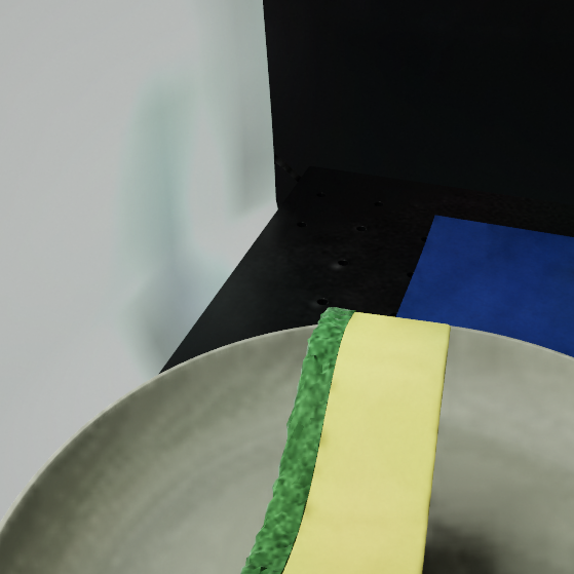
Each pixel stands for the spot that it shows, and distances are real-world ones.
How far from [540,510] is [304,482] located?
0.344 ft

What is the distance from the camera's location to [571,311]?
310 mm

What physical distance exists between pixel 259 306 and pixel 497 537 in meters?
0.135

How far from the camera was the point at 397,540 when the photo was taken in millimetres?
144

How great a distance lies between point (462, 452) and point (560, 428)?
31 millimetres

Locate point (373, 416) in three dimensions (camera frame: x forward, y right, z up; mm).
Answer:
(157, 17, -25)

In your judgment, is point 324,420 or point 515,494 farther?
point 515,494

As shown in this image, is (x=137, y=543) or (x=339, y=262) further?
(x=339, y=262)

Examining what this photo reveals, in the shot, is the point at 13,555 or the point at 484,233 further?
the point at 484,233

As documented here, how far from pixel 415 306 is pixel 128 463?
13.2 cm

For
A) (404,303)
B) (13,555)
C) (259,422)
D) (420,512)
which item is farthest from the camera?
(404,303)

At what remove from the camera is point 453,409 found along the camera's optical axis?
25.8 centimetres

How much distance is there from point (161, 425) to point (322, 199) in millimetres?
180

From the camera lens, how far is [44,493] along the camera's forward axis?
21.1cm

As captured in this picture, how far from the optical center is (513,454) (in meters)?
0.245

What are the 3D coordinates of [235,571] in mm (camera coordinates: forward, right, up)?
(214, -13, -75)

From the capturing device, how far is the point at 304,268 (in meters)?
0.342

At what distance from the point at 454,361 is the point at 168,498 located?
0.324 feet

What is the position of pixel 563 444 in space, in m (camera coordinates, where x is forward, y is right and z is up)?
(0.243, 0.084, -0.048)

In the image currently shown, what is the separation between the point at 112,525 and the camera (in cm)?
22.2

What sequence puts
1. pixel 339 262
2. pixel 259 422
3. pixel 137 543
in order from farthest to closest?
pixel 339 262 > pixel 259 422 > pixel 137 543

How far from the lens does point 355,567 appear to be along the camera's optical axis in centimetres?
13.8

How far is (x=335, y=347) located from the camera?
166mm
